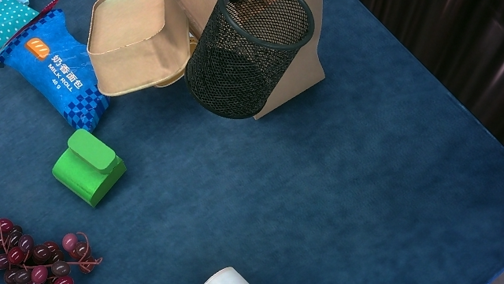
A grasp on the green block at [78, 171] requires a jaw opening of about 71 mm.
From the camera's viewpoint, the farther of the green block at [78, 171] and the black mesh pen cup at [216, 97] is the green block.
